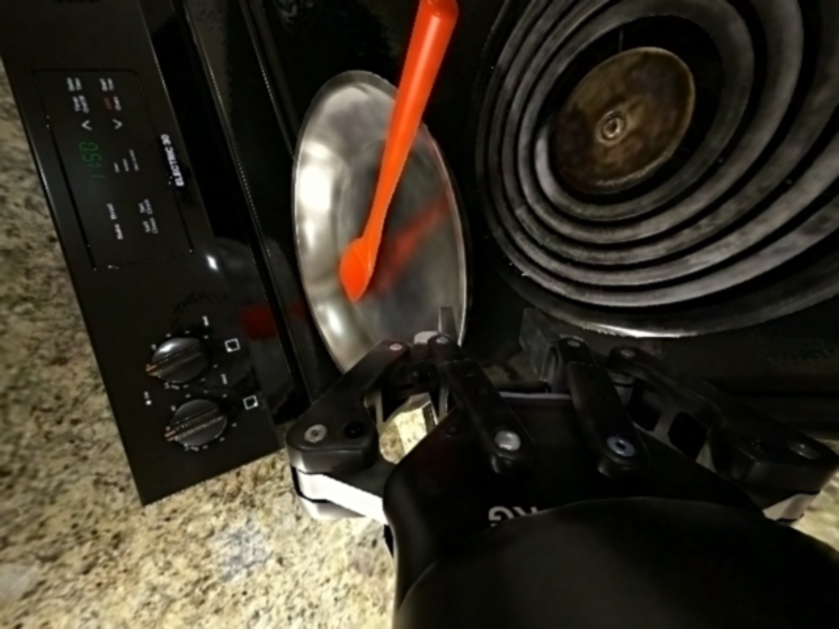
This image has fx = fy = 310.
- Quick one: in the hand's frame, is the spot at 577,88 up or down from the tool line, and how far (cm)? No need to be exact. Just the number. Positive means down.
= -12
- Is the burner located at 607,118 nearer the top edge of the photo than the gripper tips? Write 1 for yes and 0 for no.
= 1
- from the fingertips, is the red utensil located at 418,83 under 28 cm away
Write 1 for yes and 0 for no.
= 1
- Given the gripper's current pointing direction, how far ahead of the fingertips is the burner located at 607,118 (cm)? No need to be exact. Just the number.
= 3
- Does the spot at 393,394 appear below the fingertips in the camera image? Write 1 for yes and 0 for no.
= 1
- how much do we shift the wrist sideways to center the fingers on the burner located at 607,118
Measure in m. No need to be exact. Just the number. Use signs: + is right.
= 0.06
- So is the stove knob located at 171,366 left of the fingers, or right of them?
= left
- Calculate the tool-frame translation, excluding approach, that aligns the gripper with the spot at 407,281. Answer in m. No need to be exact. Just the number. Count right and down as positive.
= (-0.06, 0.02)
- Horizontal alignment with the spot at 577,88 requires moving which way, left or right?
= right
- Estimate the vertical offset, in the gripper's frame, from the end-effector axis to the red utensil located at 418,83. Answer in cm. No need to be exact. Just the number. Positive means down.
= -12
